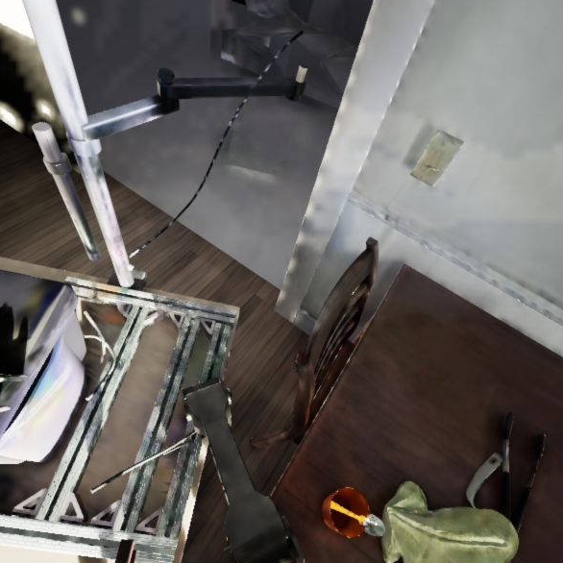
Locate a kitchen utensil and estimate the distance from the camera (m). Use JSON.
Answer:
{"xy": [488, 469], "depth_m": 0.780}

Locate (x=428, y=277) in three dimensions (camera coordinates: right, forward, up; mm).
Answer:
(488, 1108, 14)

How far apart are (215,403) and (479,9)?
2.951 feet

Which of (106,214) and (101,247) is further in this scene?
(101,247)

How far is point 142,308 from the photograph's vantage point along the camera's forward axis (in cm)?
81.3

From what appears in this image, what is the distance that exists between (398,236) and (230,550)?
0.93 metres

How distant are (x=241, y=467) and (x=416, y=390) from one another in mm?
553

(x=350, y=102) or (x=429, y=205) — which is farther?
(x=429, y=205)

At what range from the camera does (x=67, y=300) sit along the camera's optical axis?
57.4 cm

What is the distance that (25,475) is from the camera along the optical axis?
61.9 cm

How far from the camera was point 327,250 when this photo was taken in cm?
129.8

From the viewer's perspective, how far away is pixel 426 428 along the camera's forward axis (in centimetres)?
81.5

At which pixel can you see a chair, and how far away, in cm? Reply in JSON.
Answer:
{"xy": [334, 317], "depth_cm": 79.3}

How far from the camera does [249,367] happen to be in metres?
1.60

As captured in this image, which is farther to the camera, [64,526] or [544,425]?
[544,425]

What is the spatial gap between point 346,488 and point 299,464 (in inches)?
4.68

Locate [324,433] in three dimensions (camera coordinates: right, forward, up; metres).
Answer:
(0.099, 0.768, -0.349)

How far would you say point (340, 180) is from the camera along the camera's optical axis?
3.447 feet

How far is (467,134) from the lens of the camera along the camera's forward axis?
0.79 metres
